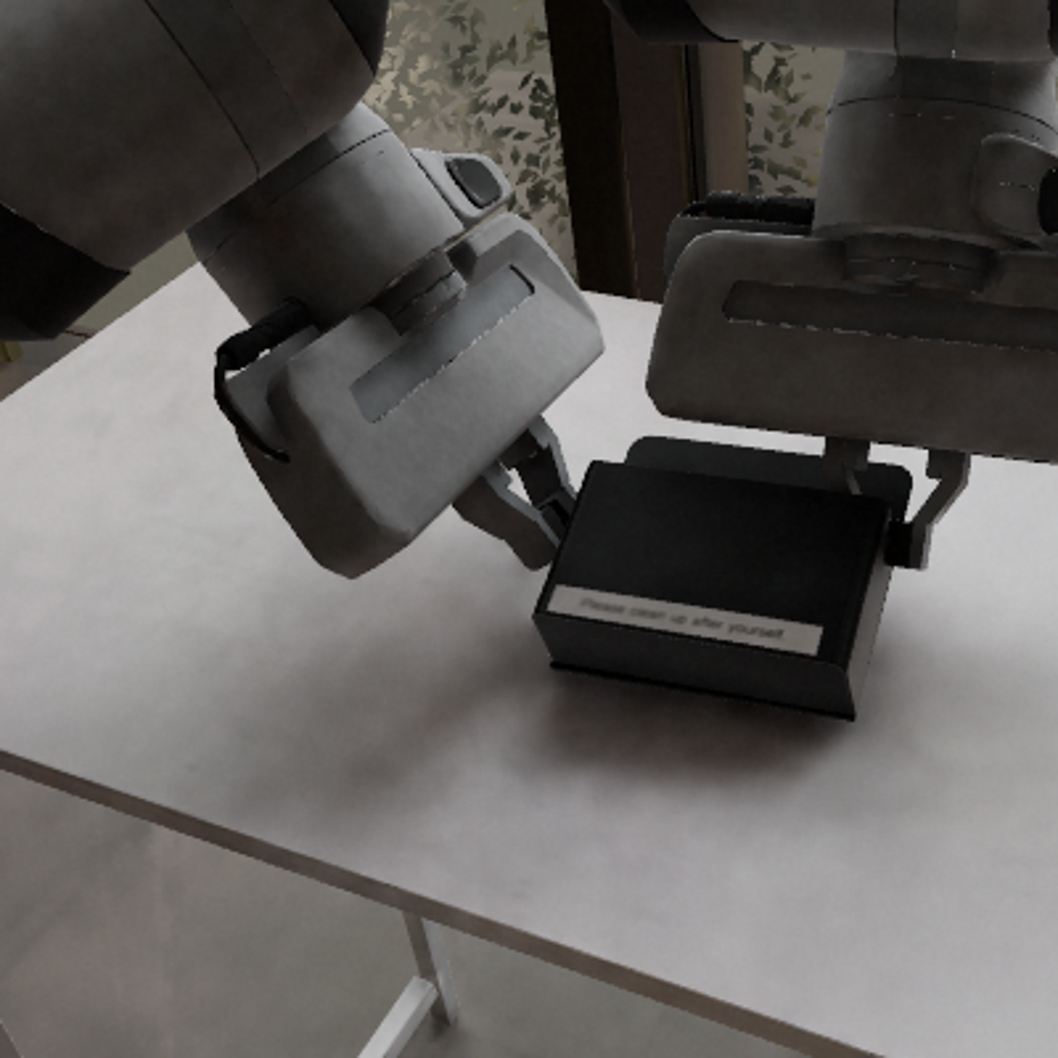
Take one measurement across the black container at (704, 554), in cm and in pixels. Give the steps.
Actual size ~ 12.5 cm
Edge pixels: (560, 539), (885, 595)
Size in pixels = sqrt((885 - 560)**2 + (595 - 539)**2) = 330 px
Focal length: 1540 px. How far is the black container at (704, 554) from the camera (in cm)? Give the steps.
Depth = focal length * actual size / size in pixels = 1540 * 12.5 / 330 = 58.3 cm
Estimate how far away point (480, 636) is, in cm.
63.3
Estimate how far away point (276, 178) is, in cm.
54.2
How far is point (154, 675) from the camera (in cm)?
62.7
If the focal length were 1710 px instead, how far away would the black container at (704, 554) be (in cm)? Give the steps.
Depth = focal length * actual size / size in pixels = 1710 * 12.5 / 330 = 64.8 cm
